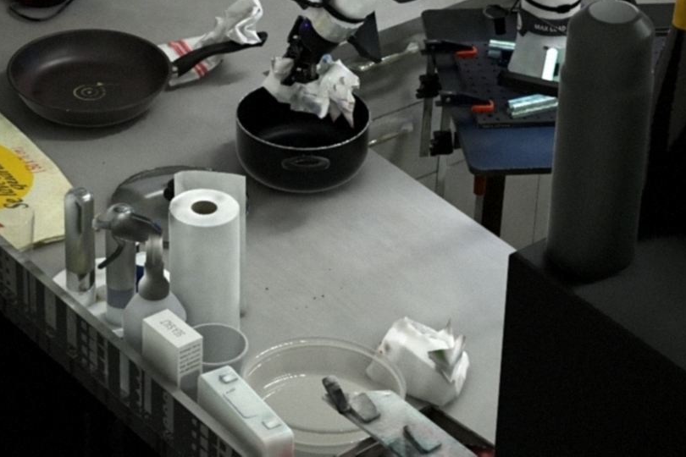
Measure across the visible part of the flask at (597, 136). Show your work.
Real span ≈ 10.7 cm
Opposite edges: (554, 133), (646, 141)
Span in pixels = √((646 - 554)² + (141 - 133)²) = 92 px
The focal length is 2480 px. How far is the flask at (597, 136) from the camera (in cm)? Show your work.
Depth = focal length × real span / span in pixels = 2480 × 10.7 / 92 = 288.4 cm
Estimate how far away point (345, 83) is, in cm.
451.5
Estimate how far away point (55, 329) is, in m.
4.092
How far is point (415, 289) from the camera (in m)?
4.244
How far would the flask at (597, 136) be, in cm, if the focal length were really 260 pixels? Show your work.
Depth = focal length × real span / span in pixels = 260 × 10.7 / 92 = 30.2 cm
